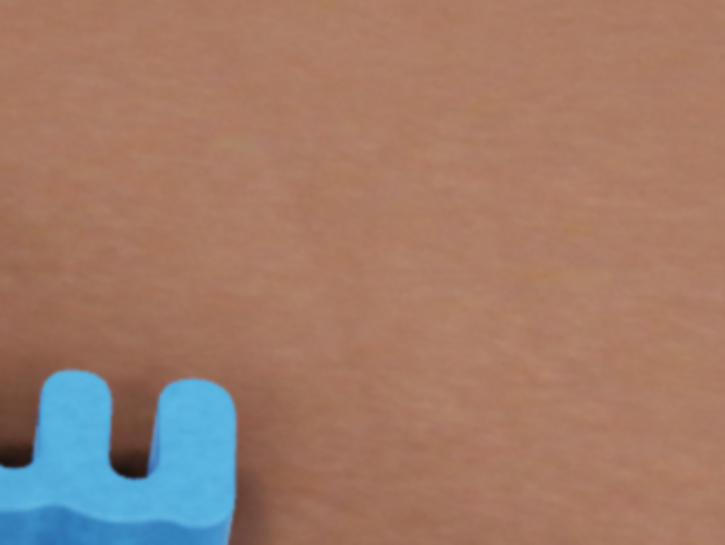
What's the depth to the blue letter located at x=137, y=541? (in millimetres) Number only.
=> 500
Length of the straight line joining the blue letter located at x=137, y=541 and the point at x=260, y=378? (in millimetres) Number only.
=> 40
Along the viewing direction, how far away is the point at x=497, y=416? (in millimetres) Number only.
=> 535
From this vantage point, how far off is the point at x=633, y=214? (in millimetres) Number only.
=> 565
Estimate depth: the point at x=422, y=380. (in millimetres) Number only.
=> 538
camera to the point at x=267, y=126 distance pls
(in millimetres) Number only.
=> 567
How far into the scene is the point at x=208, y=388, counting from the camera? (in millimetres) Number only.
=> 514
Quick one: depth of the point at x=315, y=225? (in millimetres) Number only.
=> 555
